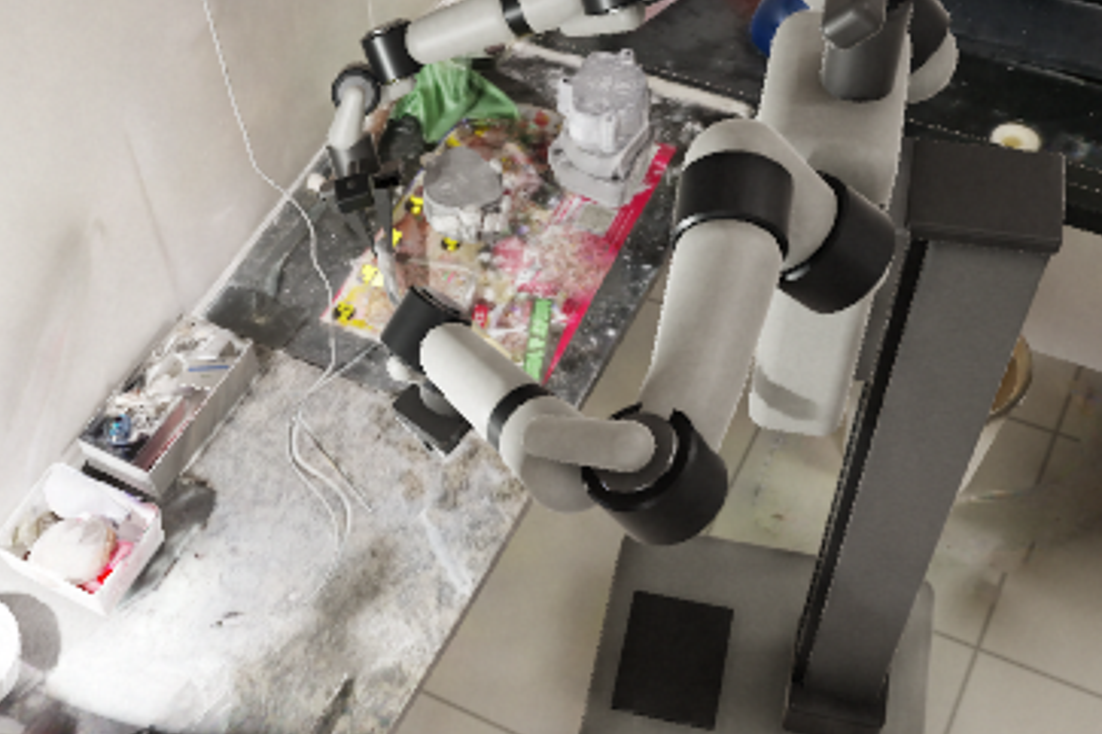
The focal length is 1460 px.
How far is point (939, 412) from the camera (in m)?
1.461
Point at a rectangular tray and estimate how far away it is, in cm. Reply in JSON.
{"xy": [135, 473], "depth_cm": 161.3}
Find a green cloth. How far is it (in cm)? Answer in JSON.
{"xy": [455, 98], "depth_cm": 193.1}
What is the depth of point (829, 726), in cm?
202.4
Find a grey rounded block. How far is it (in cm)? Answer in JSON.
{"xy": [479, 199], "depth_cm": 175.0}
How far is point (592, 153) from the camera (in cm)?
174.9
